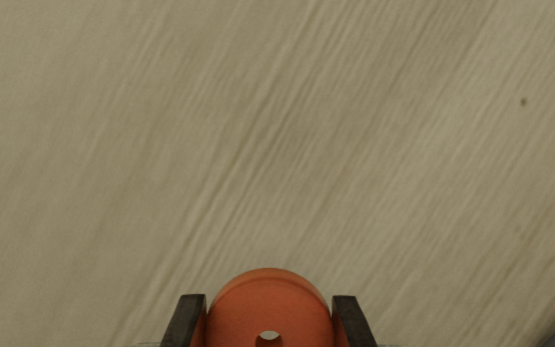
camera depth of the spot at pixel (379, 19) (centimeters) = 22
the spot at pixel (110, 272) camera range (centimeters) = 24
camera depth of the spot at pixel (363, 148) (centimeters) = 23
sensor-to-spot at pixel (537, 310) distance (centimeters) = 24
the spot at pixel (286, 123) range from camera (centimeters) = 22
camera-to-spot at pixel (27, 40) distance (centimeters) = 22
